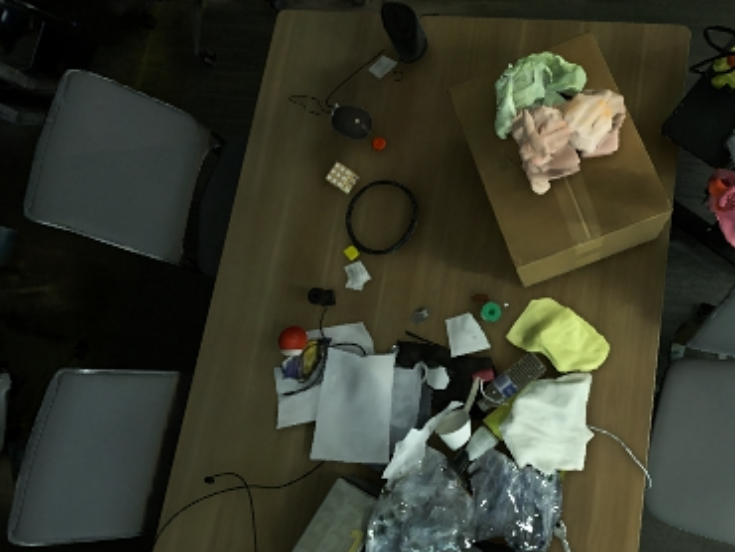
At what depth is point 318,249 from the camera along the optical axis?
1.733 m

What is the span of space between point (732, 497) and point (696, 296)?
790mm

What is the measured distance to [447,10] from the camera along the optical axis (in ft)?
8.191

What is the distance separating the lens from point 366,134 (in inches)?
66.93

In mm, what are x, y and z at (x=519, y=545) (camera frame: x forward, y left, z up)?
(1341, -336, -585)

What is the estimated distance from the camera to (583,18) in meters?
2.308

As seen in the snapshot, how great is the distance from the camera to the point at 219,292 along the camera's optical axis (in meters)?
1.807

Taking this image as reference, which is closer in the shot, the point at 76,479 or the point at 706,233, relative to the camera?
the point at 76,479

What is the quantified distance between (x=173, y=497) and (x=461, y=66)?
1.408 m

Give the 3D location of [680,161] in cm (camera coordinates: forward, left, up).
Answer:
(210.7, -114.4, 42.0)

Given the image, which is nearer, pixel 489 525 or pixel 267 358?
pixel 489 525

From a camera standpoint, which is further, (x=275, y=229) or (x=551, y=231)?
(x=275, y=229)

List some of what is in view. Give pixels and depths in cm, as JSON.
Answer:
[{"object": "speaker", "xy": [396, 18], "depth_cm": 158.6}, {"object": "brown box", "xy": [624, 195], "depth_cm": 124.3}, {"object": "clear plastic bag", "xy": [521, 495], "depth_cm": 136.8}]

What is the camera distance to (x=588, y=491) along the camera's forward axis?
1414 millimetres

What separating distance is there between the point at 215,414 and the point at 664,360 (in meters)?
1.455

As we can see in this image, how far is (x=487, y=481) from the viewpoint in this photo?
1402 mm

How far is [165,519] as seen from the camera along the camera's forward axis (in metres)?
1.744

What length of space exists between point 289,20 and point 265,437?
4.006ft
